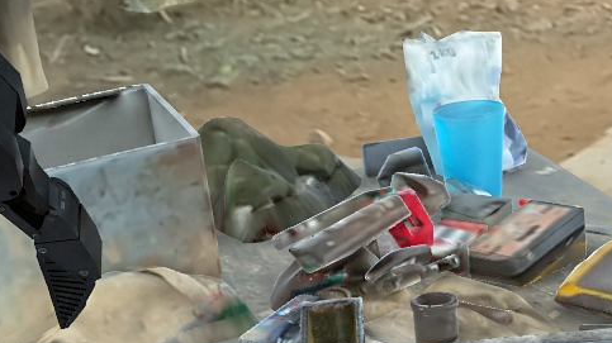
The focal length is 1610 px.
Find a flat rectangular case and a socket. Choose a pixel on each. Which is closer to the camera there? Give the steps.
Flat rectangular case: pixel (555, 239), depth ≈ 135.4 cm
Socket: pixel (432, 315), depth ≈ 120.7 cm
Compare the depths: 120.7 < 135.4
Closer to the camera: socket
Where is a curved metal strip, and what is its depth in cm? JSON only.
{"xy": [379, 267], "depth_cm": 129.4}
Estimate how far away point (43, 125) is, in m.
1.597
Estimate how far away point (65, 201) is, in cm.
80.9
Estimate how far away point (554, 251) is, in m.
1.355
